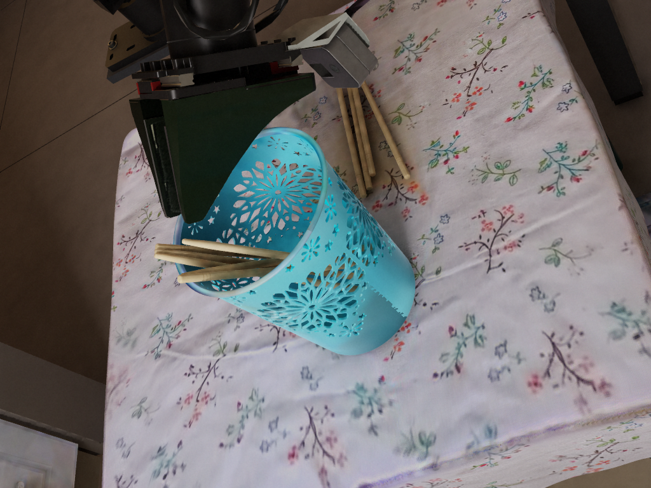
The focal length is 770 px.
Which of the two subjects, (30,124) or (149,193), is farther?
(30,124)

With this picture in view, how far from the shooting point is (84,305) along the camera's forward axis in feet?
5.093

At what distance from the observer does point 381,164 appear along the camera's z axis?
0.687m

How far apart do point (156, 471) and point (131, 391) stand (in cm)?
9.3

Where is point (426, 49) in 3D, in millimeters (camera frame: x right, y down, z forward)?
(94, -182, 714)

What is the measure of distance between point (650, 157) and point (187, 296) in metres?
0.644

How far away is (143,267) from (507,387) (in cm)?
42.6

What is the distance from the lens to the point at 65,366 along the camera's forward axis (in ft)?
4.909

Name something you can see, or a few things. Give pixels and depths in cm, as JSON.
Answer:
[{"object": "teal perforated utensil cup", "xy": [336, 220], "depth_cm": 50.1}, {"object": "chopstick", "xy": [368, 153], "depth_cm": 69.1}]

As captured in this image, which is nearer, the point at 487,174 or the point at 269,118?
the point at 269,118

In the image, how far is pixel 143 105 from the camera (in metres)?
0.500

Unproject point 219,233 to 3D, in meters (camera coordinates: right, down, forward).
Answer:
(-0.081, -0.008, 0.583)

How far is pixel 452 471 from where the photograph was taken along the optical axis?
1.748 ft

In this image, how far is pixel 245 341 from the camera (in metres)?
0.680

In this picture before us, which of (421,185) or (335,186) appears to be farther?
(421,185)

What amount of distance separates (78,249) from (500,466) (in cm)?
130.6

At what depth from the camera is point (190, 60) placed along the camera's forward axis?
1.467 feet

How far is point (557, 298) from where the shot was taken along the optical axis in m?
0.532
